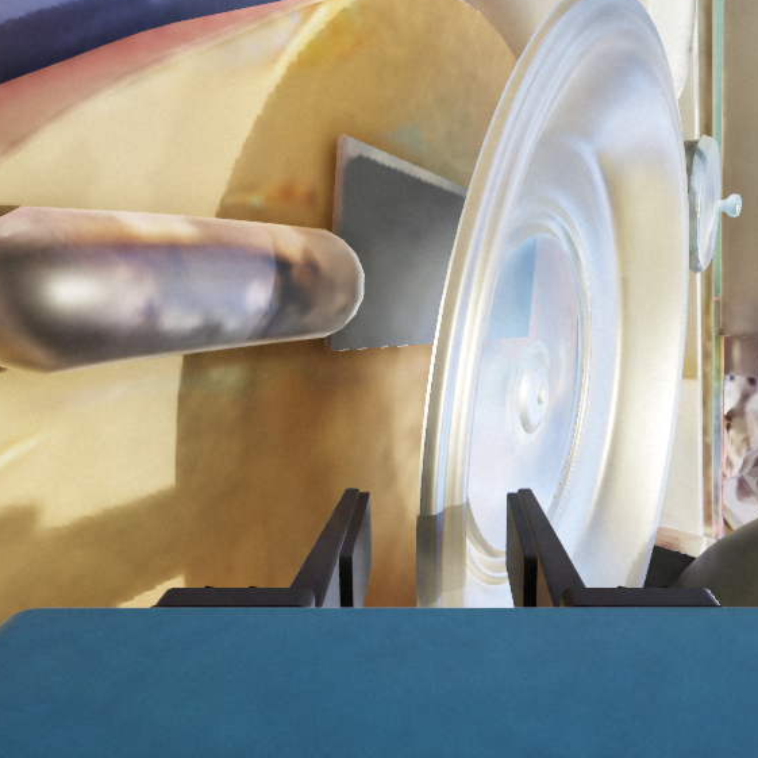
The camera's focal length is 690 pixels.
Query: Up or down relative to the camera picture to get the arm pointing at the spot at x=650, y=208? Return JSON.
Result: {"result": "up"}
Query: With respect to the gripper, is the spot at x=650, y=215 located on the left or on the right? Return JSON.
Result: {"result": "right"}
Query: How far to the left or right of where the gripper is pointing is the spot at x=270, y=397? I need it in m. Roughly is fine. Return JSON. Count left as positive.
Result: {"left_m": 0.05}
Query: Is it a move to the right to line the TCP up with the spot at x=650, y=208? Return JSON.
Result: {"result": true}
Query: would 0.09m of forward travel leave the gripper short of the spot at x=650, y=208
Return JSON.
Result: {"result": true}
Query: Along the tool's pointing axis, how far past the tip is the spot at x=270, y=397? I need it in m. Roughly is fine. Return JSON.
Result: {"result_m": 0.03}
